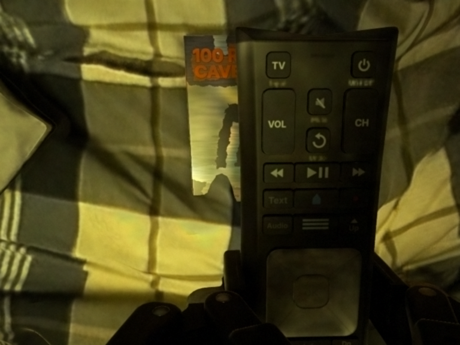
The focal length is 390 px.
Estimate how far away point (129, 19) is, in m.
0.387
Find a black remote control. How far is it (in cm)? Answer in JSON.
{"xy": [296, 153], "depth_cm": 12.9}
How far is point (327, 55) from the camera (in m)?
0.122
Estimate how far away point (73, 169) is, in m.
0.395
